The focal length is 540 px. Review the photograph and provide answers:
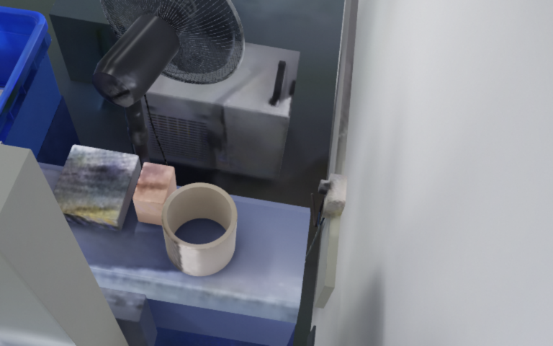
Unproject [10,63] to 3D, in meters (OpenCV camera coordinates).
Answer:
(-0.775, -0.320, 1.583)

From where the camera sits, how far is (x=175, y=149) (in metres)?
1.928

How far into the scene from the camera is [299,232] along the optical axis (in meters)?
0.694

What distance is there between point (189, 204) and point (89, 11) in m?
1.514

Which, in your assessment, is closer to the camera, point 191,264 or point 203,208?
point 191,264

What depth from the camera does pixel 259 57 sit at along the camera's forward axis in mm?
1804

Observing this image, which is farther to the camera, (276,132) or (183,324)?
(276,132)

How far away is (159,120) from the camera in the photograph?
5.884ft

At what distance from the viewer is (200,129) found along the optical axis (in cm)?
180.6

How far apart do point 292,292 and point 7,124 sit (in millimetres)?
985

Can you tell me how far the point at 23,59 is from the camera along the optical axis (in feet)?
4.428

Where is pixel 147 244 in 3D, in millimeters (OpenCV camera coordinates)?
(-157, 88, 665)

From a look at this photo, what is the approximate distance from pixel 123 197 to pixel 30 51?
2.922 ft

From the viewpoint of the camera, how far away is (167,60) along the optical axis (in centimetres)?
122.2

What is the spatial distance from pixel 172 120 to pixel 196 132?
92 millimetres

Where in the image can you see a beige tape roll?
(216, 251)

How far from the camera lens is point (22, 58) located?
135.2cm

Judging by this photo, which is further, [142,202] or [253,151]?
[253,151]
